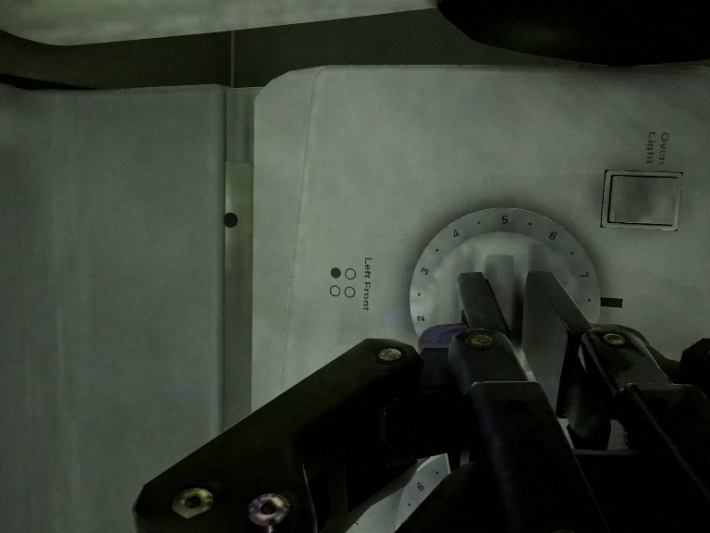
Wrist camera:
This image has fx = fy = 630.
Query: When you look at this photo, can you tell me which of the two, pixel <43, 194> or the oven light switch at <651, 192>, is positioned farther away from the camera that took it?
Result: My answer is pixel <43, 194>.
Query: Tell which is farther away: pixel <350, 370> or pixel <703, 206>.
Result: Probably pixel <703, 206>.
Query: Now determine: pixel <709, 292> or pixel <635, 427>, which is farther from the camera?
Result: Pixel <709, 292>.
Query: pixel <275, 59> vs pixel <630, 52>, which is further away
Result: Pixel <275, 59>.
